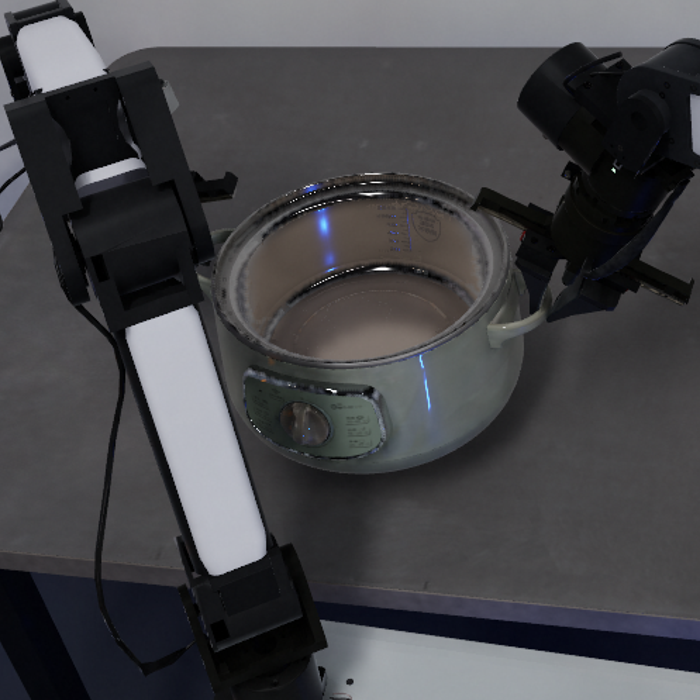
**Question:** Give me the depth of the green steamer located at <317, 282>.
**Answer:** 1.20 metres

**Question:** Give me the depth of pixel <330, 34>.
**Answer:** 1.63 metres

**Question:** Give me the depth of pixel <604, 657>.
**Answer:** 1.85 metres

**Question:** Give me the depth of pixel <216, 540>.
**Answer:** 0.85 metres

**Question:** Give me the depth of pixel <340, 186>.
**Answer:** 1.16 metres

